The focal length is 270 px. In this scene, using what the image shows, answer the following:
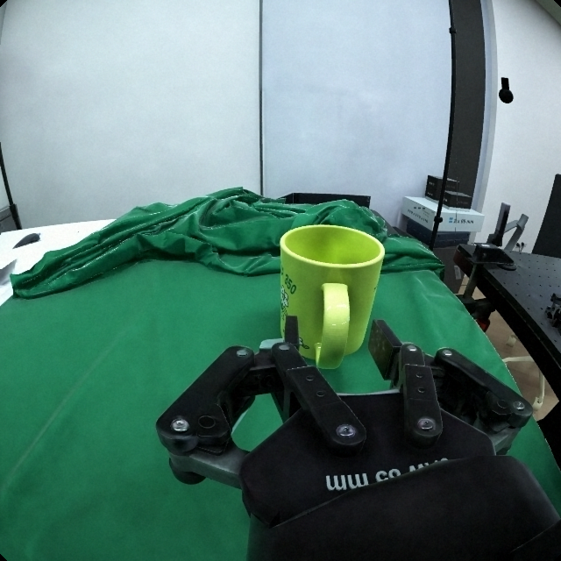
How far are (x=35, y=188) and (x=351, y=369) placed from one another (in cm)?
197.5

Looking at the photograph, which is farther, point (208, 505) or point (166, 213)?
point (166, 213)

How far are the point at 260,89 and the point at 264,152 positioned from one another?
34.1cm

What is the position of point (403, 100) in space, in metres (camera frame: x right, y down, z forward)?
(0.715, -1.046, 1.212)

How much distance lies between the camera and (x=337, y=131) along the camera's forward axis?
129.2 centimetres

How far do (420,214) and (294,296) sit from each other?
4.862 ft

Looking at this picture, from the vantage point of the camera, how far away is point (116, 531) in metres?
0.090

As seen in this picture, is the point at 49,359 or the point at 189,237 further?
the point at 189,237

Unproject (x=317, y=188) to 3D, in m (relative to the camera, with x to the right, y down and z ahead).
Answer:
(0.209, -0.515, 1.450)

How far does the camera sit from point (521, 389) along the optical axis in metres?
0.889

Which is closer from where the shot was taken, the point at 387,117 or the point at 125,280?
the point at 125,280

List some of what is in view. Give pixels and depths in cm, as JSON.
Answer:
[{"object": "yellow mug", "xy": [316, 288], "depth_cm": 19.2}]

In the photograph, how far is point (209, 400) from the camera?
82 mm

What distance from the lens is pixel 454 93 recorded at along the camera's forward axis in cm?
78.1

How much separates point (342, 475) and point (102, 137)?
167.0cm

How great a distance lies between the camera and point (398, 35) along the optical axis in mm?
990

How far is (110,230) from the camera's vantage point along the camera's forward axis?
439 mm

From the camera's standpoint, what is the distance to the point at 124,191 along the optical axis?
1292mm
